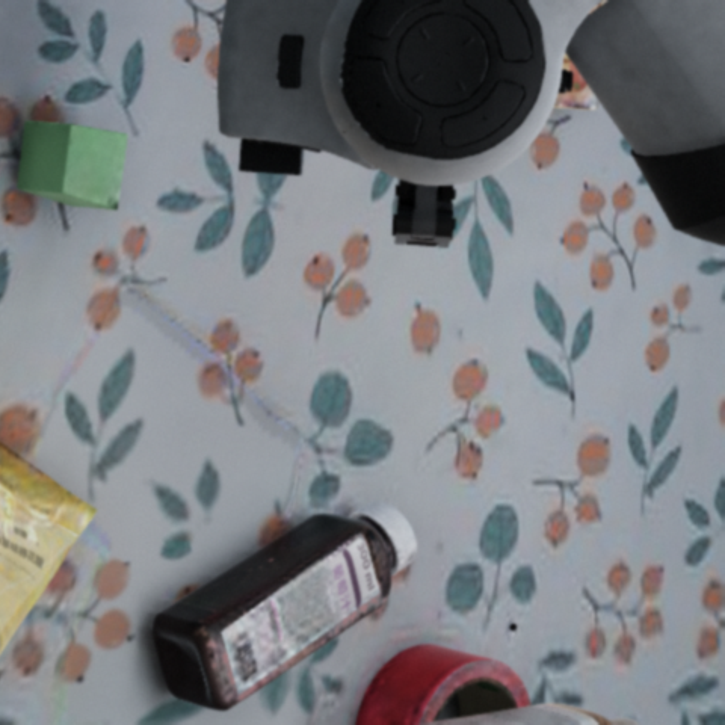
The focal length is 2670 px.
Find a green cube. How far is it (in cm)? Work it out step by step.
Position in the image: (88, 174)
Edge pixels: (21, 158), (123, 171)
Size in pixels = sqrt((123 - 21)**2 + (171 - 158)**2) = 103 px
Physical size ~ 5.1 cm
Depth = focal length * physical size / size in pixels = 2670 * 5.1 / 103 = 132.2 cm
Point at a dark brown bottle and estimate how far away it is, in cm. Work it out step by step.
Position in the image: (204, 665)
Edge pixels: (164, 679), (389, 536)
Size in pixels = sqrt((389 - 164)**2 + (679 - 536)**2) = 267 px
Physical size ~ 14.8 cm
Depth = focal length * physical size / size in pixels = 2670 * 14.8 / 267 = 148.0 cm
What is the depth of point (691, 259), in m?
1.651
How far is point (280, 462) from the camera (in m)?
1.446
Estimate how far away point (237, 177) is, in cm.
140.4
